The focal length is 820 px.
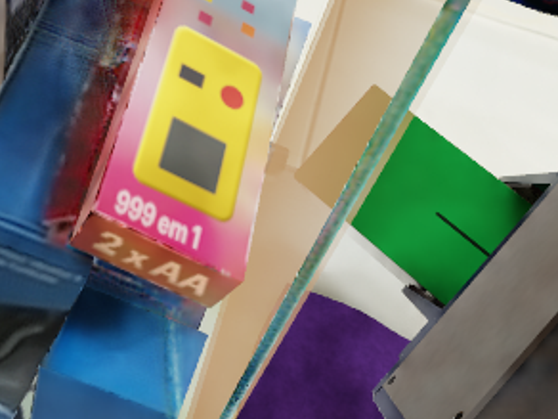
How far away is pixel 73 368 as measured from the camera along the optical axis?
0.358 m

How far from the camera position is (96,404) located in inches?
14.54

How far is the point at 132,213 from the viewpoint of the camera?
284mm

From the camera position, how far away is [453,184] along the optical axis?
1.309ft

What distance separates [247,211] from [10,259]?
0.302ft

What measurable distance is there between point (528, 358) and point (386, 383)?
0.271ft

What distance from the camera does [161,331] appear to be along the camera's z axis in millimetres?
381

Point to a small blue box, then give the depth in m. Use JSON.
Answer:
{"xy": [136, 358], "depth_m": 0.369}

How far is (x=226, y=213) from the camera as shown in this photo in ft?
1.006

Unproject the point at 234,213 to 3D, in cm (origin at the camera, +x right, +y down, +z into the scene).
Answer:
(-1.8, 0.1, 30.9)

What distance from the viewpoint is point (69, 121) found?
0.348m

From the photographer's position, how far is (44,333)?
34.0 centimetres

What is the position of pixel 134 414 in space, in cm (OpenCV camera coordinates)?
(-6.5, 9.1, 36.6)
